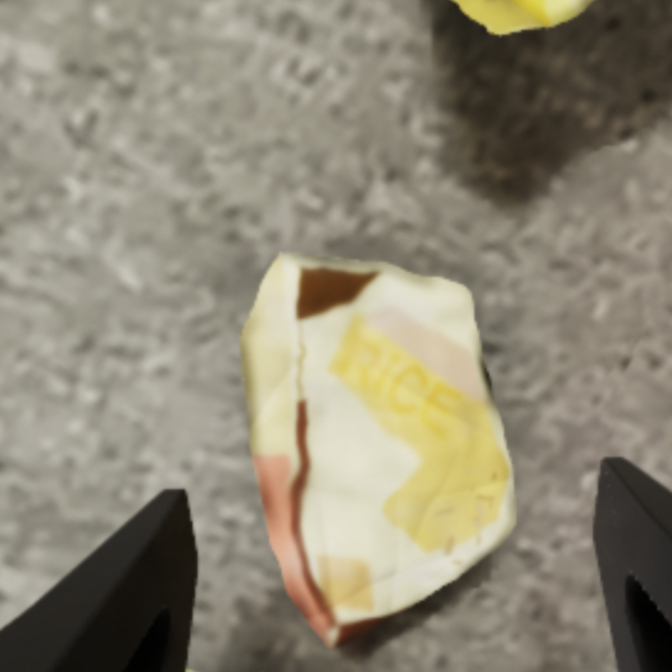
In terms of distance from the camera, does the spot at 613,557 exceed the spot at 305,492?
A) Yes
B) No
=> B) No
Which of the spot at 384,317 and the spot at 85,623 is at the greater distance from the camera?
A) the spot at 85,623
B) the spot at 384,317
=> B) the spot at 384,317
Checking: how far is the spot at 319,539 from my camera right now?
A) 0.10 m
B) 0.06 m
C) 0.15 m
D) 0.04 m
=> C) 0.15 m
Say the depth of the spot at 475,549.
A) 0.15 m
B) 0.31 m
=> A) 0.15 m
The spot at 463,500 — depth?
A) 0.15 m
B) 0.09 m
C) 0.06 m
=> A) 0.15 m
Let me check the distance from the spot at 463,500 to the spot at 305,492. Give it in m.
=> 0.03 m.
